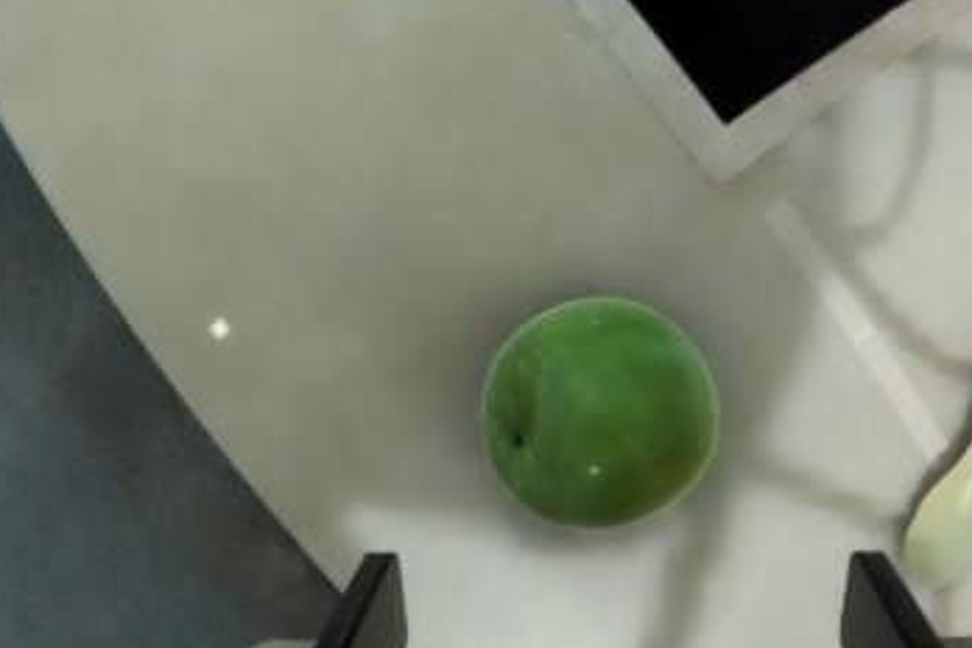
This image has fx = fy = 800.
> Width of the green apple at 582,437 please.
The green apple at 582,437 is roughly 7.0cm across.
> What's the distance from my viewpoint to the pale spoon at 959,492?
Relative to the camera, the pale spoon at 959,492 sits at a depth of 29.0cm.
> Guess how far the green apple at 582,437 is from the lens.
The scene depth at the green apple at 582,437 is 21.2cm.
